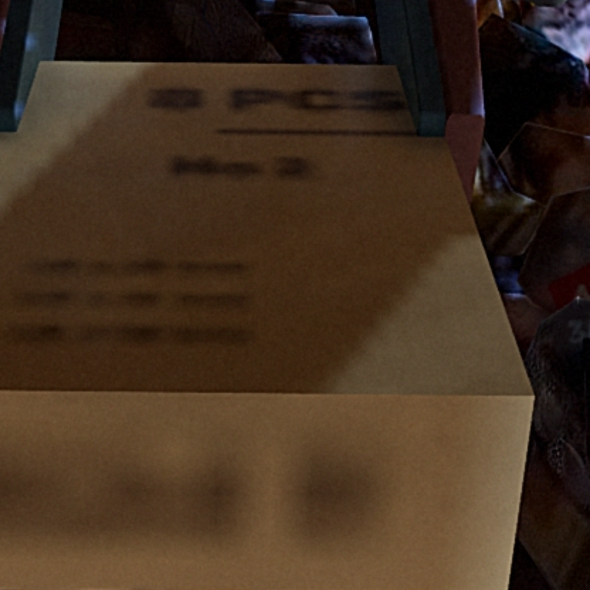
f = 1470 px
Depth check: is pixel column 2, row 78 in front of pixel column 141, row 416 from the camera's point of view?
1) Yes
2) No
2) No
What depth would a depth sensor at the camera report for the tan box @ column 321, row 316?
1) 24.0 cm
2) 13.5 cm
2) 13.5 cm
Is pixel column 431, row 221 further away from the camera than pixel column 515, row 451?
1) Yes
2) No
1) Yes
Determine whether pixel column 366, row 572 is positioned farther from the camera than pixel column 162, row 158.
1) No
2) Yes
1) No
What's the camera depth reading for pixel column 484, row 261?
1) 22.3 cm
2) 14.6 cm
2) 14.6 cm
